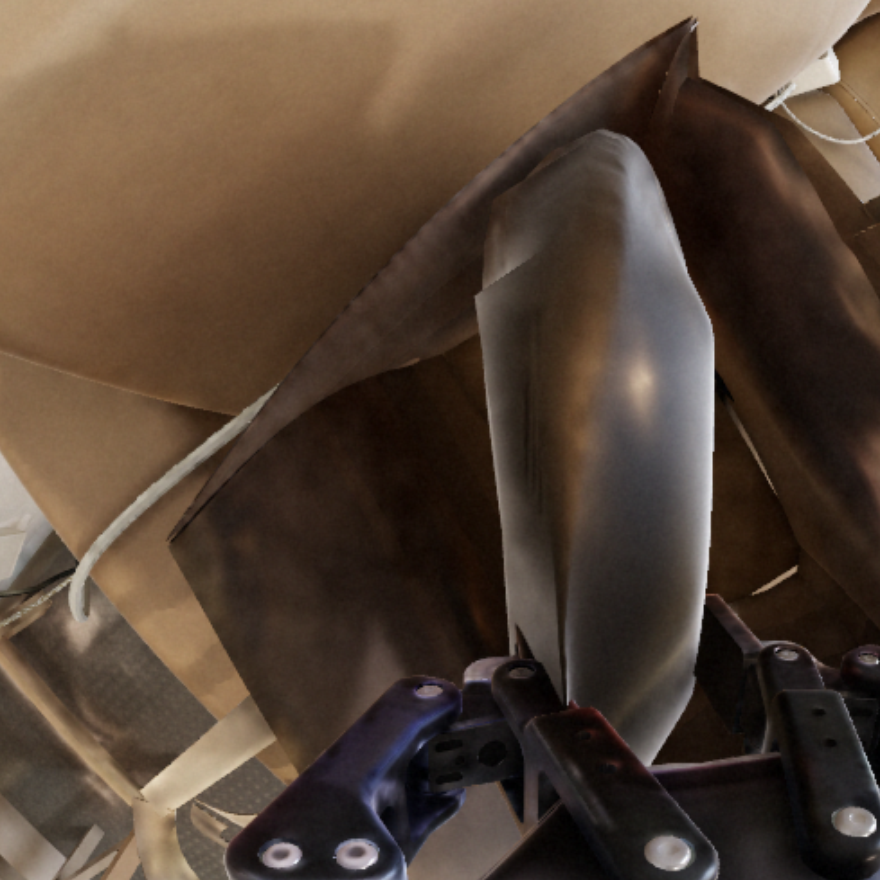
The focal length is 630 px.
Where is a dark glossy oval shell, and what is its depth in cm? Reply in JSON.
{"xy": [627, 493], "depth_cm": 11.0}
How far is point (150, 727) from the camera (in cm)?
108.2
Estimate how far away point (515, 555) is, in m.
0.137
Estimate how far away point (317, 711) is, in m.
0.202
